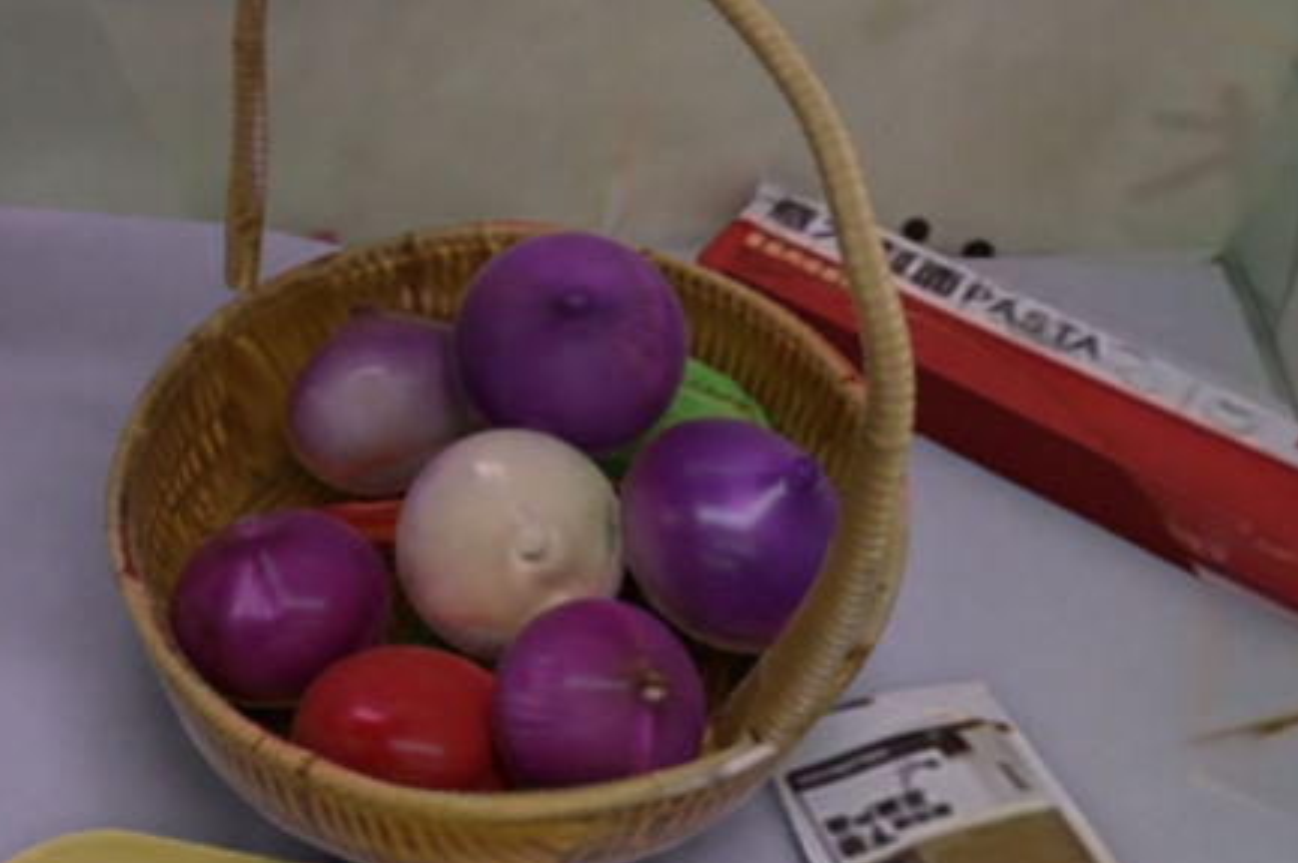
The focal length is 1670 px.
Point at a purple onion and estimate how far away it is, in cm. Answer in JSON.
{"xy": [601, 358], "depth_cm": 54.6}
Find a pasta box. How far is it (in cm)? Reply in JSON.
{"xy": [1278, 480], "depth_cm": 63.5}
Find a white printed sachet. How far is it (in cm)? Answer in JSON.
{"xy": [936, 807], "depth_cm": 56.7}
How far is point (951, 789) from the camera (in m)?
0.572
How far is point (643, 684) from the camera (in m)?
0.484
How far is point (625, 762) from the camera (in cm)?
48.9
